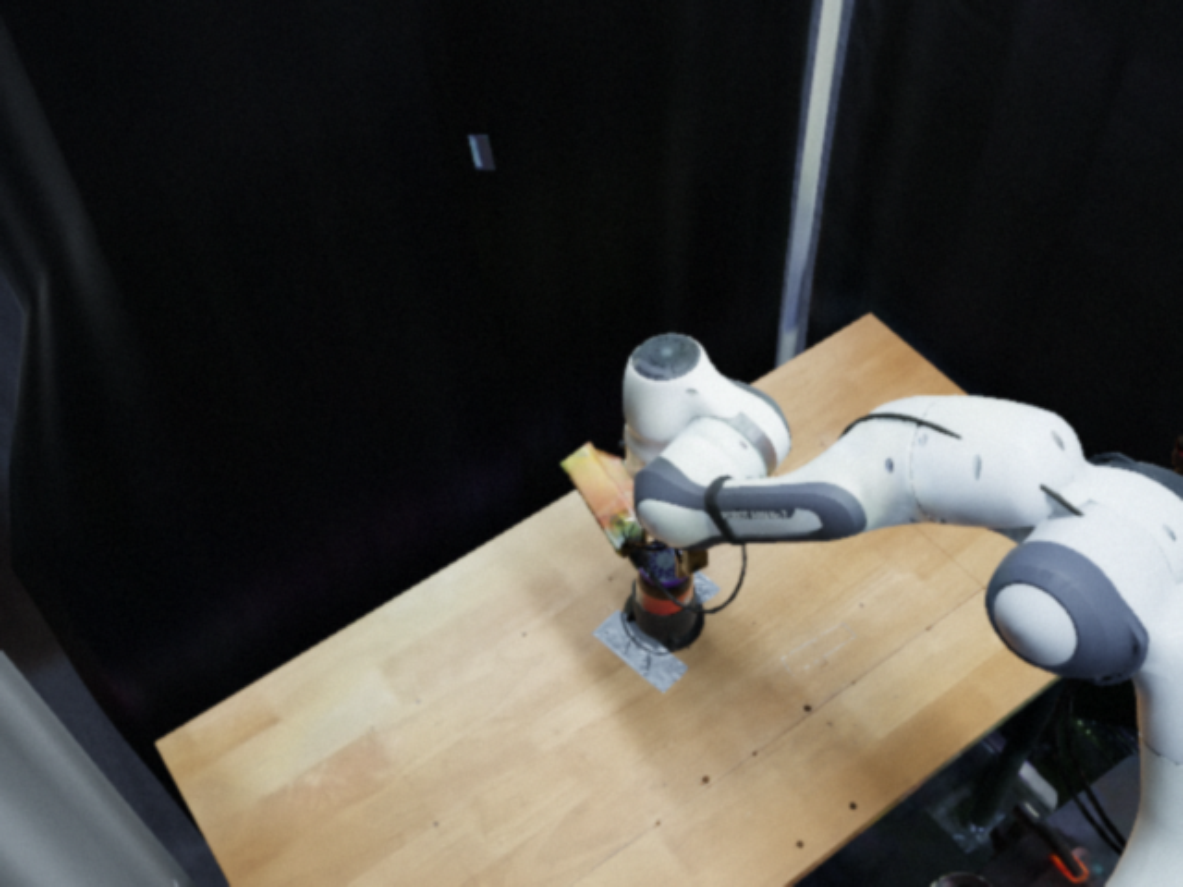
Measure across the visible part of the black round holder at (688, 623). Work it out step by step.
True size ≈ 10.4 cm
Edge pixels: (626, 602), (696, 638)
Size in the image = √((696 − 626)² + (638 − 602)²) = 79 px
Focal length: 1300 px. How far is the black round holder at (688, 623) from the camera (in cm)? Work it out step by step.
Distance = focal length × true size ÷ size in the image = 1300 × 10.4 ÷ 79 = 171.1 cm
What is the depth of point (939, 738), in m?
1.580
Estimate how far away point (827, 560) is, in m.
1.739
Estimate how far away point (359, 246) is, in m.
1.573
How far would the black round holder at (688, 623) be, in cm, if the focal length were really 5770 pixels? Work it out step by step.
Distance = focal length × true size ÷ size in the image = 5770 × 10.4 ÷ 79 = 759.6 cm
